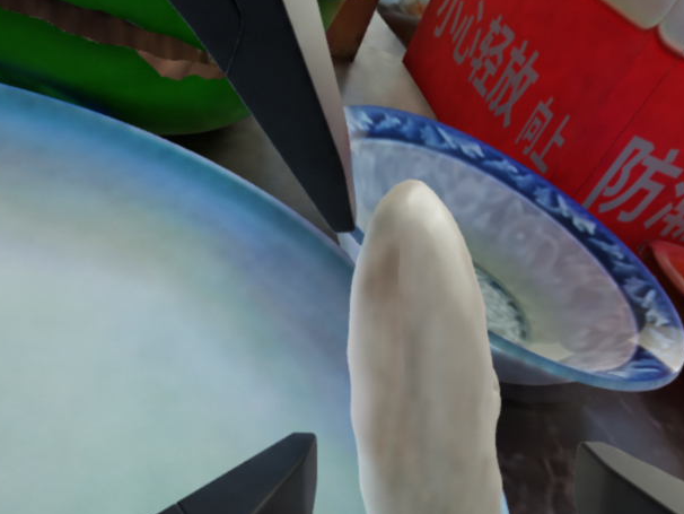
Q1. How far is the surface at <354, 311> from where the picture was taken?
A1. It's 10.7 cm away.

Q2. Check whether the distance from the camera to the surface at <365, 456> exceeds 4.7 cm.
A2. Yep

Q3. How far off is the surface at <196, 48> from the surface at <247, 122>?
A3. Roughly 11.5 cm in a straight line.

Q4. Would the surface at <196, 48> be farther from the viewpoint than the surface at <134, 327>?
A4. Yep

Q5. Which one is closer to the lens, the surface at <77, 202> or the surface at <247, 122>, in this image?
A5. That would be the surface at <77, 202>.

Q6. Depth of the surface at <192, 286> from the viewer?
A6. I'd say 21.6 cm.

